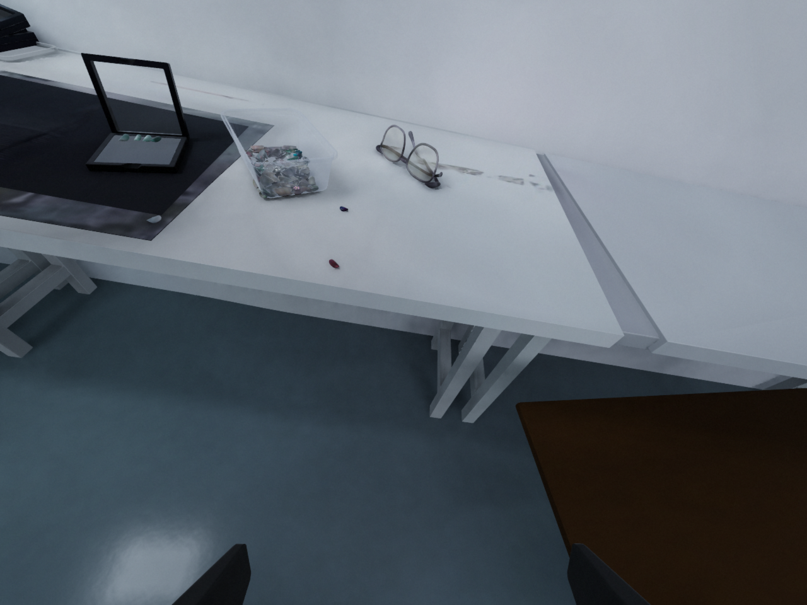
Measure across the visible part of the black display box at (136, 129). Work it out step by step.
Actual size ≈ 15.0 cm
Endpoints: (134, 59), (138, 172)
Apparent size = √((138 − 134)² + (172 − 59)²) = 113 px
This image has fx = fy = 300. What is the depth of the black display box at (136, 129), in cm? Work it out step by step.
Distance from the camera = focal length × actual size ÷ apparent size = 300 × 15.0 ÷ 113 = 39.8 cm
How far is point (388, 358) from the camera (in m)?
1.12
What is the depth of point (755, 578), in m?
0.46
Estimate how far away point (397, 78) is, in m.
0.60
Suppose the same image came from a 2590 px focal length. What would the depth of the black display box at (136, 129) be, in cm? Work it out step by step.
Distance from the camera = focal length × actual size ÷ apparent size = 2590 × 15.0 ÷ 113 = 343.8 cm
